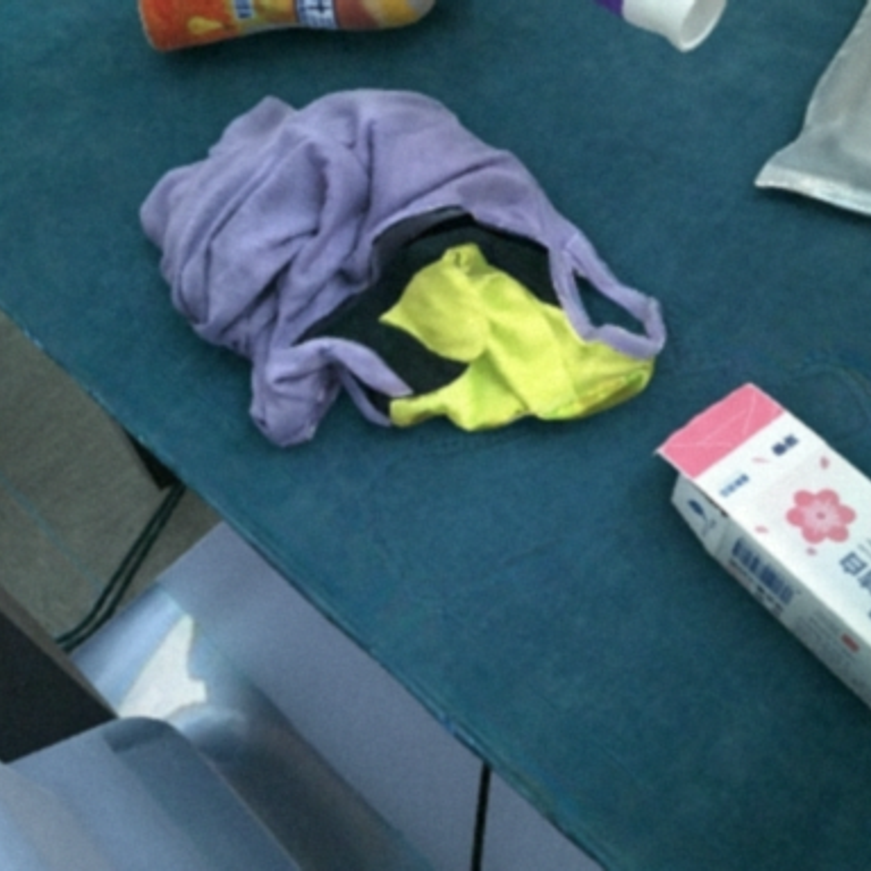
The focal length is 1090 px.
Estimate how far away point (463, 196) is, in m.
0.555
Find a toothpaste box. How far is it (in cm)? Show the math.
Position in the image: (801, 547)
Edge pixels: (755, 597), (868, 479)
Apparent span = sqrt((868 - 755)**2 + (597 - 479)**2) = 163 px
True span ~ 6.8 cm
Depth = focal length * true span / apparent span = 1090 * 6.8 / 163 = 45.5 cm
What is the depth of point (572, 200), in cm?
61.4
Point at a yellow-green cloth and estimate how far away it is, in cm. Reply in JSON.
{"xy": [497, 309], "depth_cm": 54.9}
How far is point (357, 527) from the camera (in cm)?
53.2
